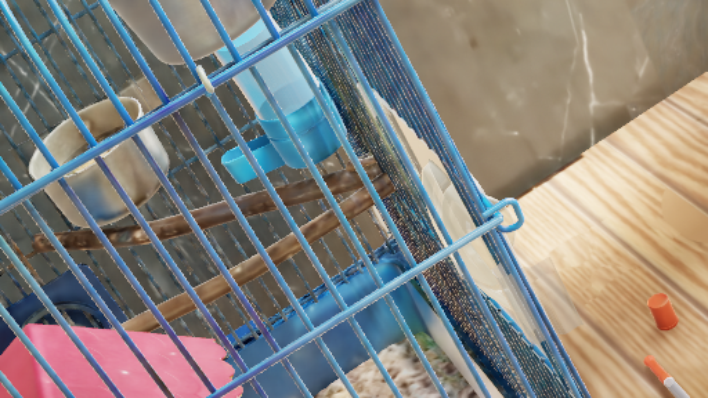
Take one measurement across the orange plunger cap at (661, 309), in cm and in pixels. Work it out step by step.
Actual size ~ 2.8 cm
Endpoints: (654, 295), (670, 328)
Apparent size = sqrt((670 - 654)**2 + (328 - 295)**2) = 37 px
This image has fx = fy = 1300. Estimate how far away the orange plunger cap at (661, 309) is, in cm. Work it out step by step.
Distance = focal length * actual size / apparent size = 1300 * 2.8 / 37 = 98.4 cm
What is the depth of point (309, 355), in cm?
107.7
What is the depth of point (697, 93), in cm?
121.2
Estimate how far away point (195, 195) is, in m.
1.104
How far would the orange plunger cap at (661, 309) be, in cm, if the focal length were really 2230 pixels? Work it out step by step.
Distance = focal length * actual size / apparent size = 2230 * 2.8 / 37 = 168.8 cm
